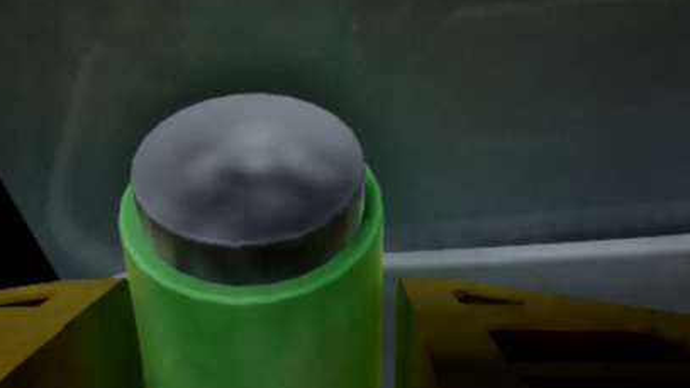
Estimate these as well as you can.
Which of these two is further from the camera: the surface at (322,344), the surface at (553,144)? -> The surface at (553,144).
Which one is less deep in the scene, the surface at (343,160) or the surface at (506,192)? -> The surface at (343,160).
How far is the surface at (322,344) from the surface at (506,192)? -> 1.6 inches.
